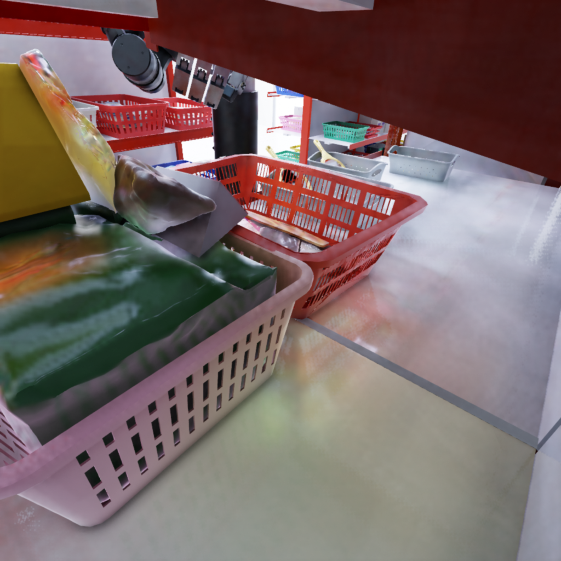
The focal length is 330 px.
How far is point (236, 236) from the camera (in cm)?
34.4
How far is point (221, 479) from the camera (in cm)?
26.2
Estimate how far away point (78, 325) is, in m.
0.197
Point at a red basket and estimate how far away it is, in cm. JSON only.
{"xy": [386, 232], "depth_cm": 38.8}
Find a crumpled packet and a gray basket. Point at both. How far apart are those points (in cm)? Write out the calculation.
Crumpled packet: pixel (158, 205), depth ~ 27.7 cm
Gray basket: pixel (438, 162), depth ~ 93.9 cm
Gap across the image ~ 61.0 cm
Depth gap = 93.9 - 27.7 = 66.2 cm
Straight-line distance = sqrt(gap across the image**2 + depth gap**2) = sqrt(61.0**2 + 66.2**2) = 90.0 cm
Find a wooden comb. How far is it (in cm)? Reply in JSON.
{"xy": [301, 235], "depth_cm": 54.7}
